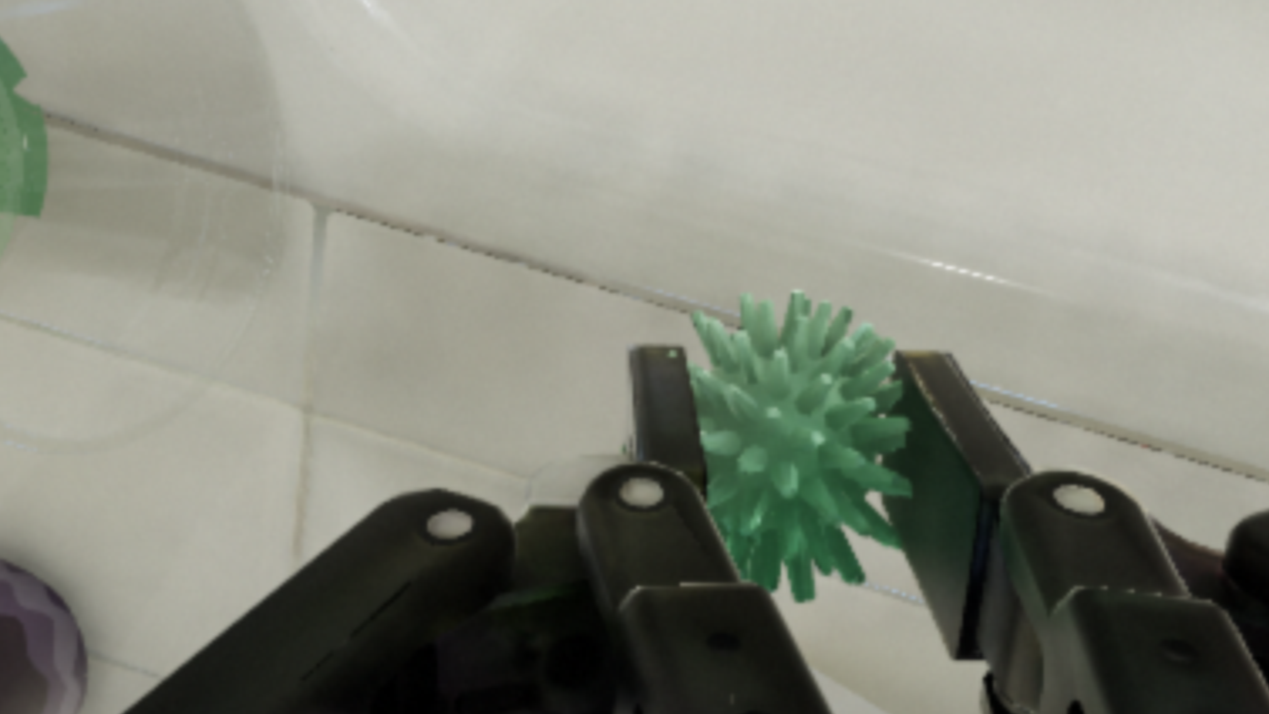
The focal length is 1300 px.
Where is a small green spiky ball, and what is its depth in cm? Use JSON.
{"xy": [806, 463], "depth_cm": 15.7}
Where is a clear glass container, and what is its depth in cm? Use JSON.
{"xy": [69, 85], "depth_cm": 26.5}
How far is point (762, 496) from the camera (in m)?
0.157
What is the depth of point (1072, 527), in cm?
12.0
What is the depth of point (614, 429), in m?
0.279
